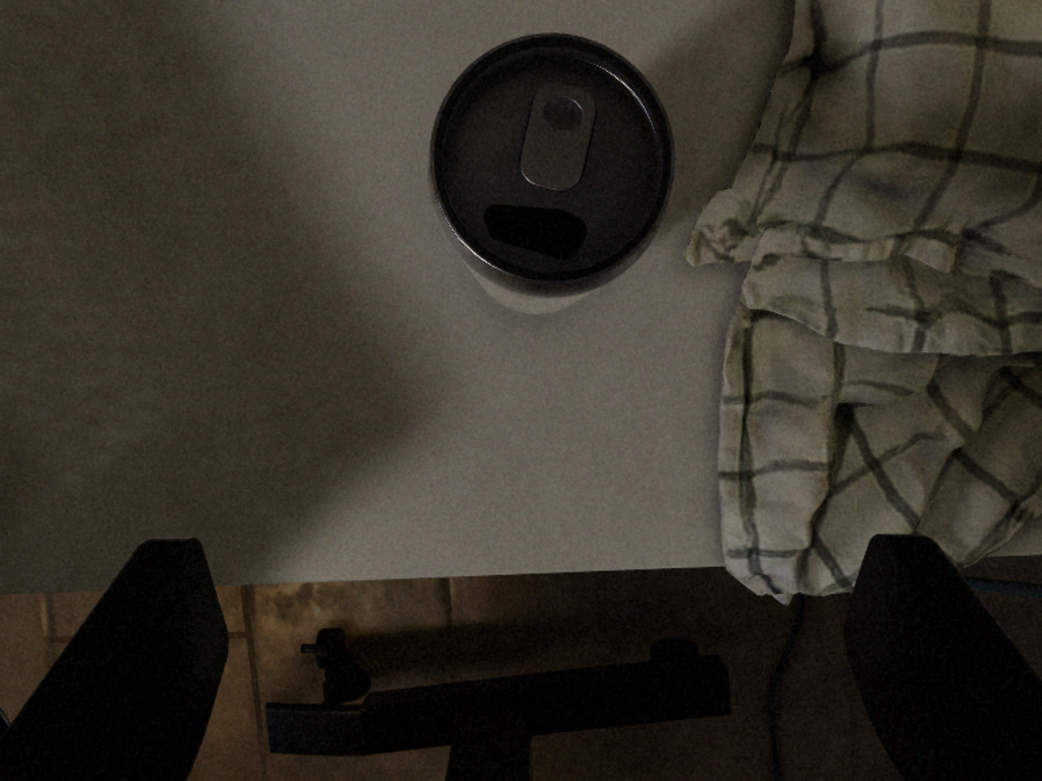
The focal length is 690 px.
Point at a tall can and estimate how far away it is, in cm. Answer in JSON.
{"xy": [544, 122], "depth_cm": 15.2}
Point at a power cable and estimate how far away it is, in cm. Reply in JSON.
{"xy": [776, 673], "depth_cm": 108.3}
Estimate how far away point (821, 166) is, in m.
0.289
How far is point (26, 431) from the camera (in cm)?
30.8
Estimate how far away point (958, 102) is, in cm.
24.5
